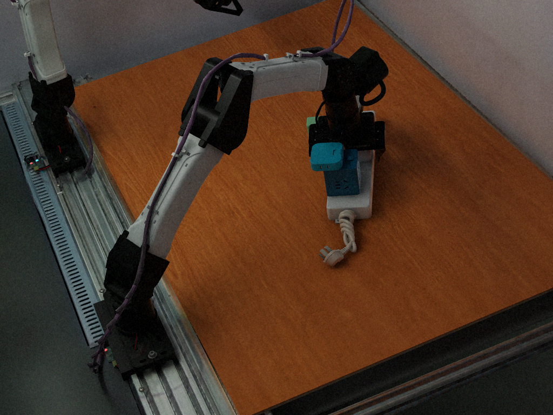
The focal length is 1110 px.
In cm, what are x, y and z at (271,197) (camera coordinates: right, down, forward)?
(-0.9, -1.9, 206.1)

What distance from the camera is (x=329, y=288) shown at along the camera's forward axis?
1.845m

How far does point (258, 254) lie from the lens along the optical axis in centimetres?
193.9

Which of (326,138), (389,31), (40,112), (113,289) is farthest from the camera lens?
(389,31)

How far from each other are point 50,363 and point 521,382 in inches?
49.26

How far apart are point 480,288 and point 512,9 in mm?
503

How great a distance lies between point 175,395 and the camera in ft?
5.596

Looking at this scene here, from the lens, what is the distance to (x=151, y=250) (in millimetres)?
1730

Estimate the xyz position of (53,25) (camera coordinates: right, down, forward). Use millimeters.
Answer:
(-430, -351, 2136)

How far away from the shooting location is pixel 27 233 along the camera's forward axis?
2.095 m

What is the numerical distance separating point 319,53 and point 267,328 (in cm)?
46.0

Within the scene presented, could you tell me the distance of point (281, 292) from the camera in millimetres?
1856

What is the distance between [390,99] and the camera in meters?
2.256

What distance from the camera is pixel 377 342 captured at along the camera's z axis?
5.684ft

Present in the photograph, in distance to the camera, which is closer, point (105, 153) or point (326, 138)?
point (326, 138)

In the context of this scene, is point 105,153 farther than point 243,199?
Yes

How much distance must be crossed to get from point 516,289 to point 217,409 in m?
0.513
